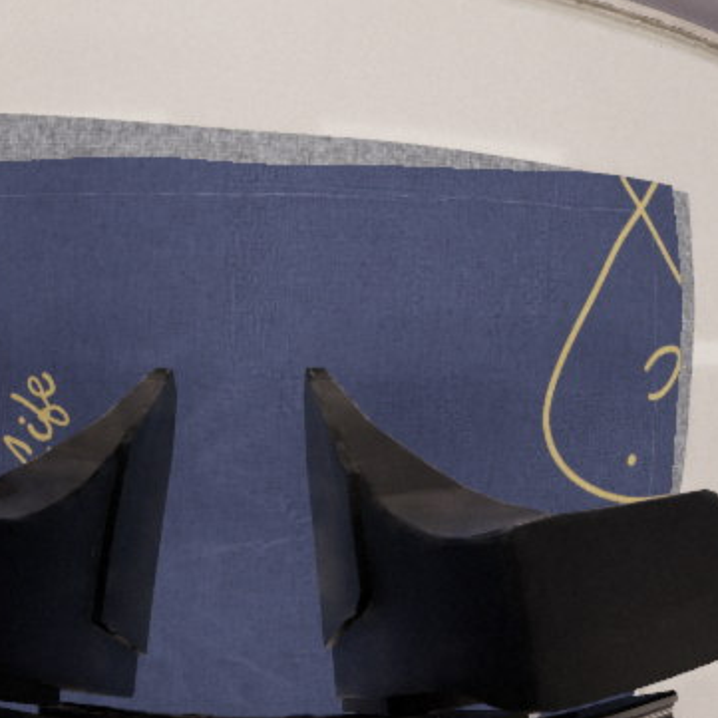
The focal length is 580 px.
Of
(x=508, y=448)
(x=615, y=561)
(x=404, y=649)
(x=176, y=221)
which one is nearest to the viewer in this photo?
(x=615, y=561)

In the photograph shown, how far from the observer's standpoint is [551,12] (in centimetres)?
33.9

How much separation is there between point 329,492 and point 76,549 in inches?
1.96

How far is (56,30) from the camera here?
26.6cm

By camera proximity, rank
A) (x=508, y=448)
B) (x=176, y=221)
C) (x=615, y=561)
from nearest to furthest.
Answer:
(x=615, y=561) < (x=176, y=221) < (x=508, y=448)

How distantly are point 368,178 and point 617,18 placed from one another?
0.25 meters

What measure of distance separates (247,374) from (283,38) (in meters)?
0.19

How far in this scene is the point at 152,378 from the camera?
13.0 centimetres

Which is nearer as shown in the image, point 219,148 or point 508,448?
point 219,148

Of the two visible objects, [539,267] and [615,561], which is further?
[539,267]

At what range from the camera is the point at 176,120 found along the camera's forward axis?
0.921 feet

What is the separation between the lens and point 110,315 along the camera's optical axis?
10.79 inches

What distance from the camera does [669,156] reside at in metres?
0.34

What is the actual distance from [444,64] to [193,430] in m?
0.25

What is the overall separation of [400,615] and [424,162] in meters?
0.28

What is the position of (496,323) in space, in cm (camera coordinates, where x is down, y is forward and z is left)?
(-1.9, 31.3, -7.6)

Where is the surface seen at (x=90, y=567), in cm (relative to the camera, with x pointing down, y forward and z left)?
(3.3, 7.7, 3.9)

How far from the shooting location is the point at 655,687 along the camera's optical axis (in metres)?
0.34

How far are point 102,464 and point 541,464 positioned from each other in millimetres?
279

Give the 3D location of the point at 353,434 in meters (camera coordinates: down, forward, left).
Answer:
(0.014, 0.104, 0.001)

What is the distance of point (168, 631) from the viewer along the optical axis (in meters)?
0.28

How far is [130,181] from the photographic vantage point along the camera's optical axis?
27.5cm

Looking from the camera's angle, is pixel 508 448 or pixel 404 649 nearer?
pixel 404 649
